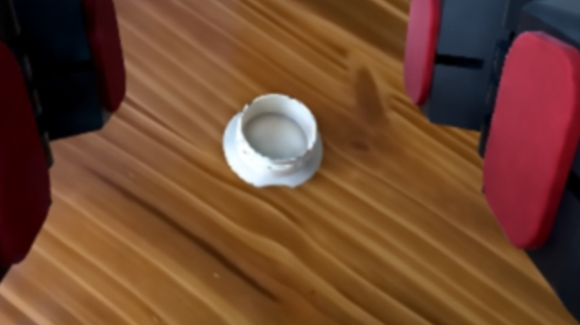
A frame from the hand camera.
What's the range from the camera to the white lid near [271, 132]?
315 mm
What's the range from the camera to the spot at pixel [50, 233]?
263 mm
What's the range from the camera to the spot at pixel [491, 274]?
299 mm
What's the range from the camera to the spot at pixel [68, 48]?
122 mm
What's the range from the camera to the spot at pixel [212, 126]?
315 mm
What's the range from the camera to the spot at pixel [458, 162]?
337 mm
